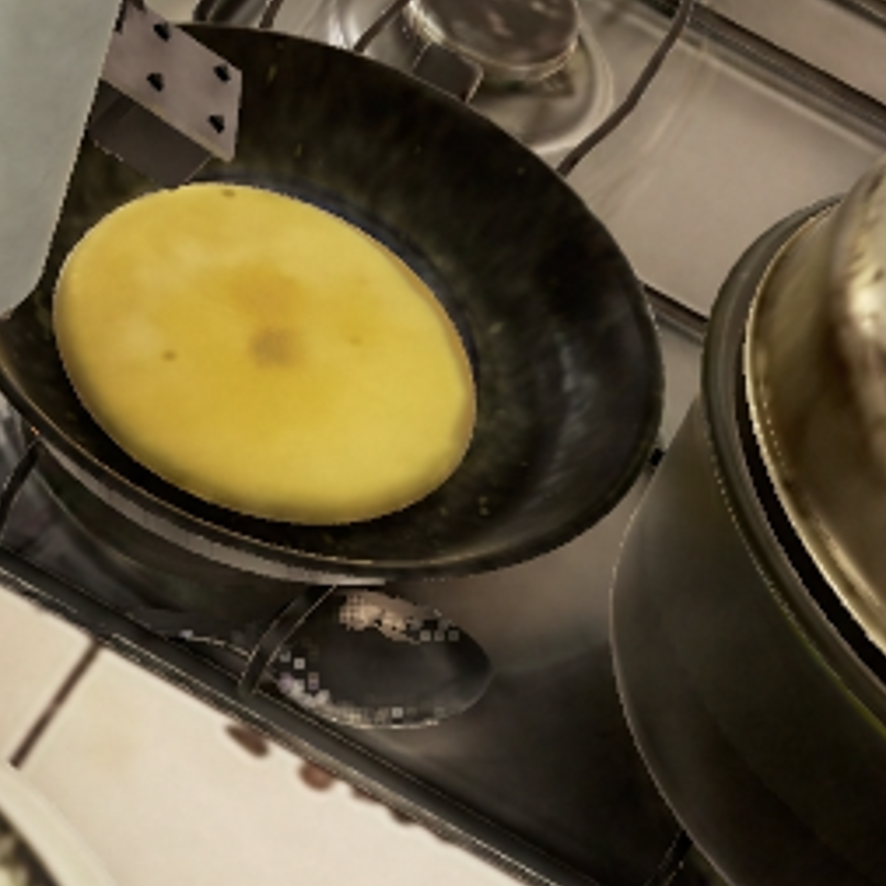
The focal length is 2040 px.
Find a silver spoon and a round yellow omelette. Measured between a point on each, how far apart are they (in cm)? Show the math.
Silver spoon: at (341, 639), depth ≈ 64.3 cm
Round yellow omelette: at (302, 355), depth ≈ 63.5 cm
Offset in the image plane ≈ 8.9 cm
Depth offset = 64.3 - 63.5 = 0.8 cm
Straight-line distance = √(offset in the image plane² + depth offset²) = √(8.9² + 0.8²) = 8.9 cm
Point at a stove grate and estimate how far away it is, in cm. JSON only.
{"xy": [520, 852], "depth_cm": 60.3}
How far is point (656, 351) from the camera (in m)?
0.638
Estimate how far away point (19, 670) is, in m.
0.484
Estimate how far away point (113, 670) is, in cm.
49.1
